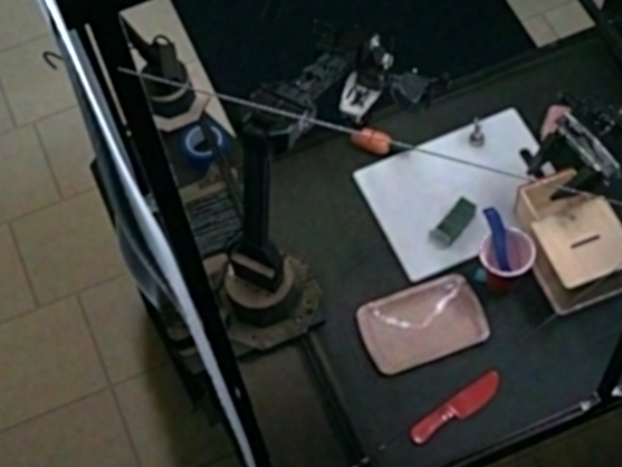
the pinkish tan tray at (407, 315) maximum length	0.22 meters
